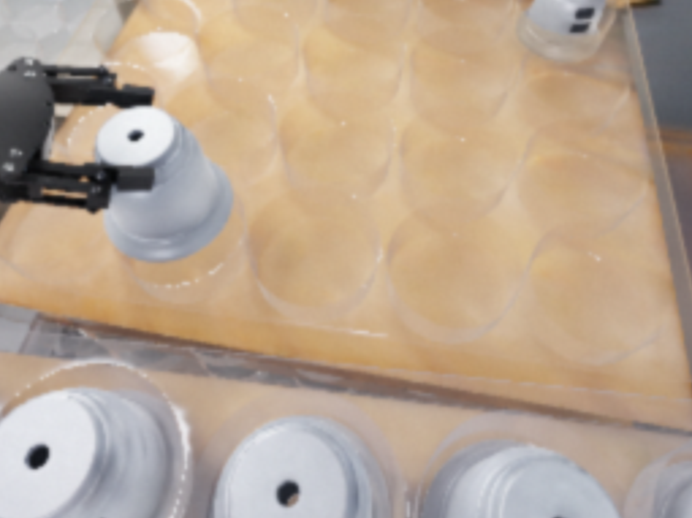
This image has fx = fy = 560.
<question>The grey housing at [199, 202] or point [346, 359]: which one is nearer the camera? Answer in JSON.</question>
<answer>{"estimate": "grey housing at [199, 202]"}</answer>
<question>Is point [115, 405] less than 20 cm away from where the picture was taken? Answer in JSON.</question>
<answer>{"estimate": false}</answer>
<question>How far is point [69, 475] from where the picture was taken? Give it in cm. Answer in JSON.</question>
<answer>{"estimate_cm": 25.0}</answer>
